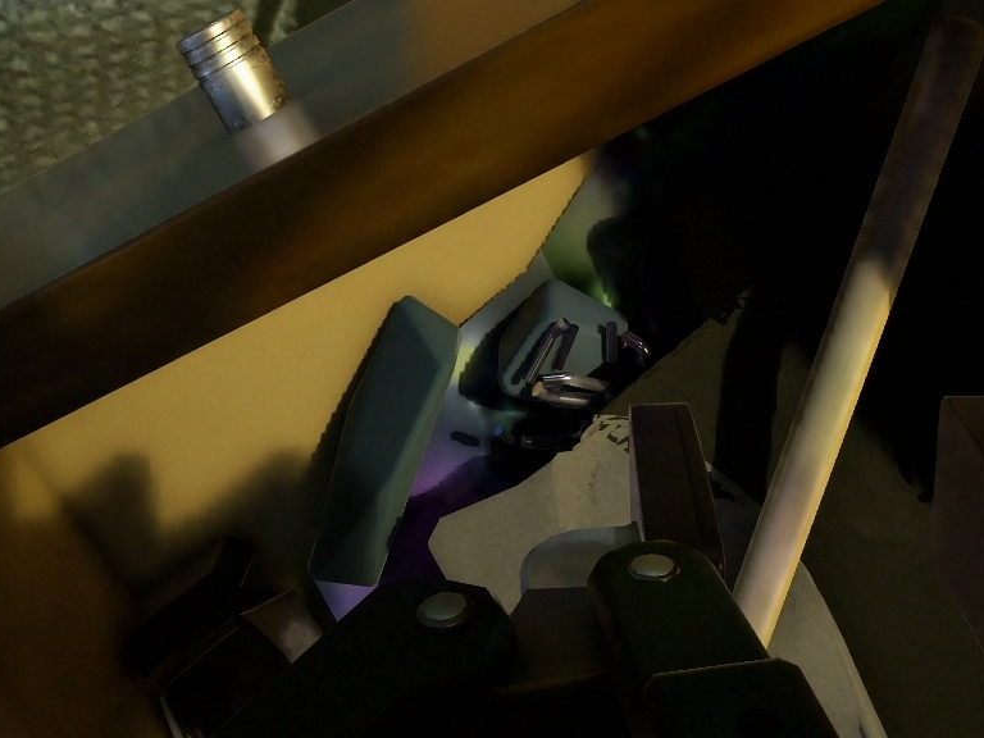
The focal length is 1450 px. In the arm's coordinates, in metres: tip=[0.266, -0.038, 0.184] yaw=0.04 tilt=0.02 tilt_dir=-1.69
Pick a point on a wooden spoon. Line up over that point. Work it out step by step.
Wooden spoon: pixel (952, 58)
Going straight down, the gripper lands at: (689, 121)
Offset right in the picture ≈ 0.046 m
Offset up in the picture ≈ 0.024 m
Picture right, in the arm's axes = (cos(yaw), sin(yaw)) = (cos(0.04), sin(0.04)) = (0.999, 0.040)
Picture up, in the arm's axes = (-sin(yaw), cos(yaw)) = (-0.040, 0.999)
Move = offset right × picture right + offset up × picture up = 0.046 × (0.999, 0.040) + 0.024 × (-0.040, 0.999) = (0.045, 0.026) m
New position = tip + move = (0.266, -0.038) + (0.045, 0.026) = (0.311, -0.012) m
Length of the move = √(0.045² + 0.026²) = 0.052 m
Lined up before moving (within 0.02 m)? 0.052 ≥ 0.02, so no
